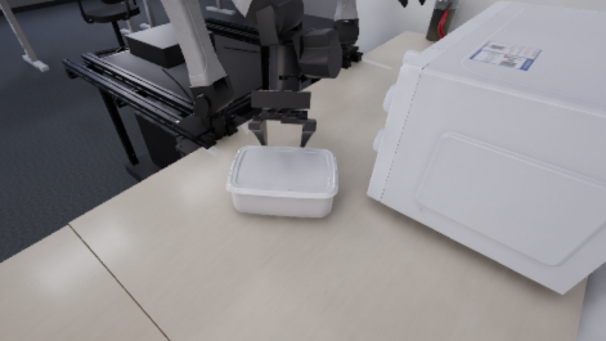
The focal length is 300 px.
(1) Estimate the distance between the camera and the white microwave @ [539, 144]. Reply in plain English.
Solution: The depth of the white microwave @ [539, 144] is 372 mm.
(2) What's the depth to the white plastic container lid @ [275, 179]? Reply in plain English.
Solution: The camera's distance to the white plastic container lid @ [275, 179] comes out to 519 mm.
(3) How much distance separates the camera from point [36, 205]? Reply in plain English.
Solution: The camera is separated from point [36, 205] by 1483 mm.
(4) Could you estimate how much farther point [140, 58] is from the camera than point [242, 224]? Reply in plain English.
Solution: The camera's distance to point [140, 58] is greater than its distance to point [242, 224] by 602 mm.
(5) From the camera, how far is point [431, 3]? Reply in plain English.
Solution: The depth at point [431, 3] is 1323 mm.
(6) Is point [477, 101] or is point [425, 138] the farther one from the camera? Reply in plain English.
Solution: Depth comparison of point [477, 101] and point [425, 138]: the farther is point [425, 138].
